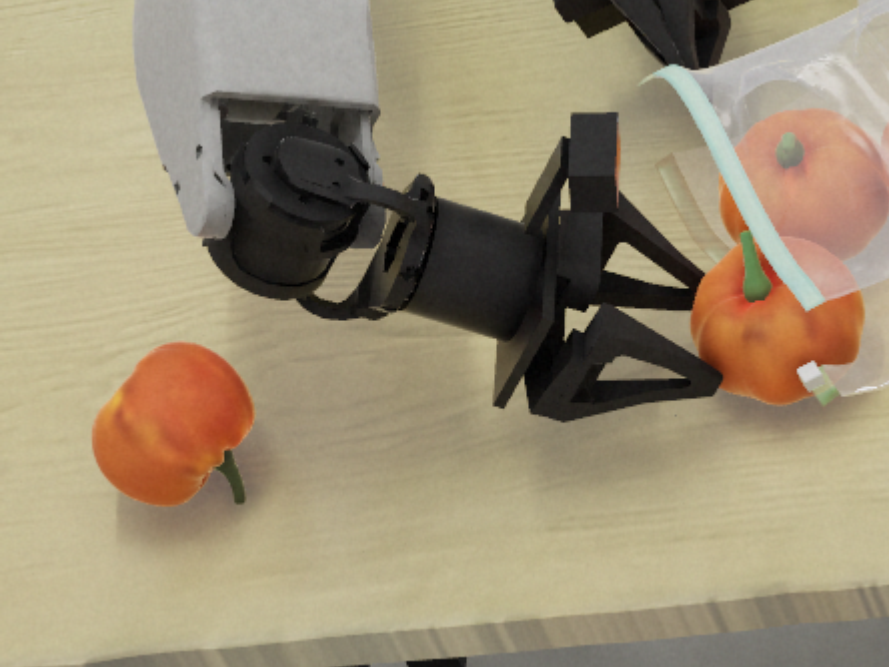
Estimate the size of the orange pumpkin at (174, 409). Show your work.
Actual span ≈ 8.1 cm
Endpoints: (163, 506), (183, 340)
Span in pixels = √((183 − 163)² + (506 − 340)²) = 167 px
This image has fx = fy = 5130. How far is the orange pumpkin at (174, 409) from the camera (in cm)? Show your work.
Distance from the camera = focal length × actual span / span in pixels = 5130 × 8.1 / 167 = 248.8 cm
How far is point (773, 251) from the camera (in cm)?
238.7
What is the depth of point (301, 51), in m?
2.423
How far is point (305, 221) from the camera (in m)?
2.375
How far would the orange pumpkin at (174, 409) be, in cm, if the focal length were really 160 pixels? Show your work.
Distance from the camera = focal length × actual span / span in pixels = 160 × 8.1 / 167 = 7.8 cm
